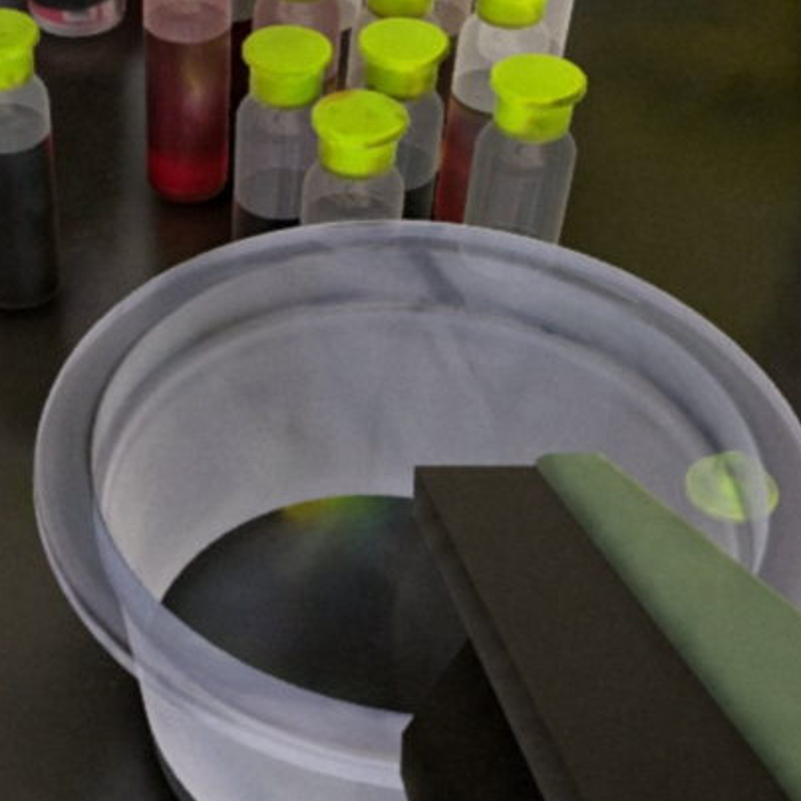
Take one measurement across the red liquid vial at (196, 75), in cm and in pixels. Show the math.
True size: about 1.8 cm
Edge pixels: (145, 75), (230, 75)
Apparent size = 230 - 145 = 85 px
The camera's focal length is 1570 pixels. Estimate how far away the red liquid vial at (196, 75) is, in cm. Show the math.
Distance = focal length * true size / apparent size = 1570 * 1.8 / 85 = 33.2 cm
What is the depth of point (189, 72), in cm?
32.5
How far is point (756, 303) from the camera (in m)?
0.324
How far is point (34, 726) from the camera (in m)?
0.248
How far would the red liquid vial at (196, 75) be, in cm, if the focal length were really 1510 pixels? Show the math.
Distance = focal length * true size / apparent size = 1510 * 1.8 / 85 = 32.0 cm
